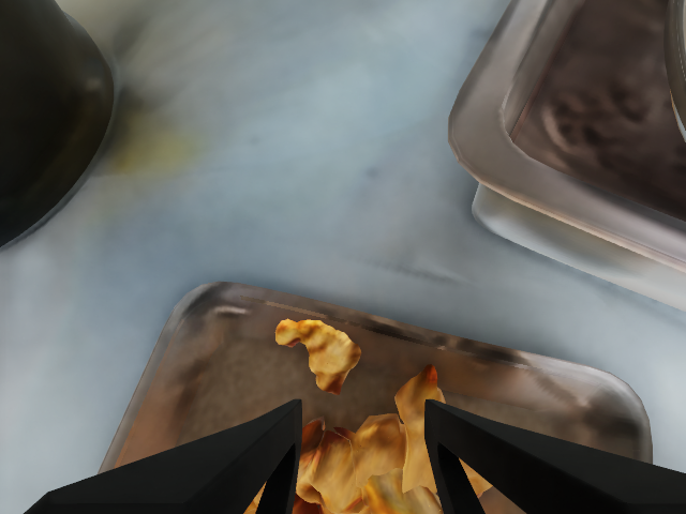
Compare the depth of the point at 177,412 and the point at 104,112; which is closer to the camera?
the point at 177,412
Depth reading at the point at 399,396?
approx. 15.9 cm
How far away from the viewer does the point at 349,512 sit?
approx. 14.3 cm
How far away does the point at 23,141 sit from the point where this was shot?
approx. 17.7 cm
